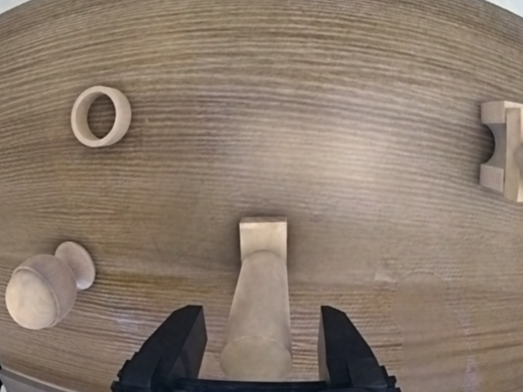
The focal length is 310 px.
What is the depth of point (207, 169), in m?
0.195
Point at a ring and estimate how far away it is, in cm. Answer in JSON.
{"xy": [78, 105], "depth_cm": 16.4}
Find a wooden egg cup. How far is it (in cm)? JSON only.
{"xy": [69, 256], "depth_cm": 20.6}
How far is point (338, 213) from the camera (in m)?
0.205
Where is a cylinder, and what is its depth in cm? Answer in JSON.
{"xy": [262, 326], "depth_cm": 11.9}
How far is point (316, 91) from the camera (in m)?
0.179
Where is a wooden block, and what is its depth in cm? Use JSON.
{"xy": [497, 118], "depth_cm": 16.0}
